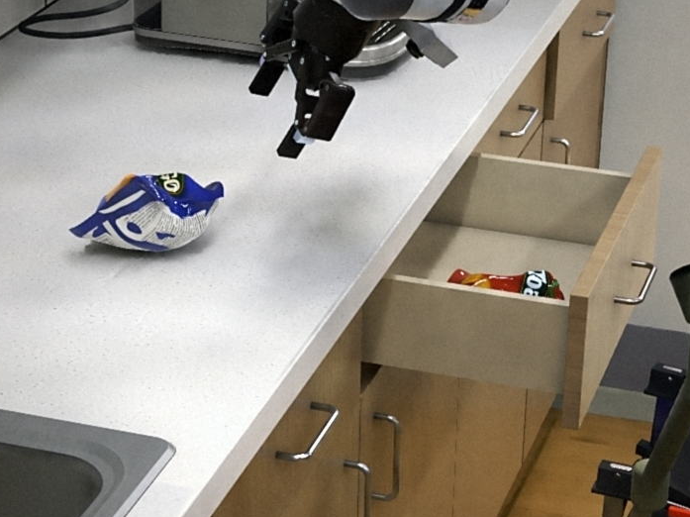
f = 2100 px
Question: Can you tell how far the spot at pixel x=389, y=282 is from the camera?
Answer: 2.19 m

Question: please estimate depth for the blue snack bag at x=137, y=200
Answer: 2.01 m

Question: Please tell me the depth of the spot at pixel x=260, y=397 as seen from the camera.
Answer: 1.80 m

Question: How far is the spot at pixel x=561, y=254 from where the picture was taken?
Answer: 2.48 m

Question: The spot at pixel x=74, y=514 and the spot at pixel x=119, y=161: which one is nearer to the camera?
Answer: the spot at pixel x=74, y=514

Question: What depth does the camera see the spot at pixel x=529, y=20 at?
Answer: 2.75 m

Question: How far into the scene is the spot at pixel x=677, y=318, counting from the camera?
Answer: 3.55 m

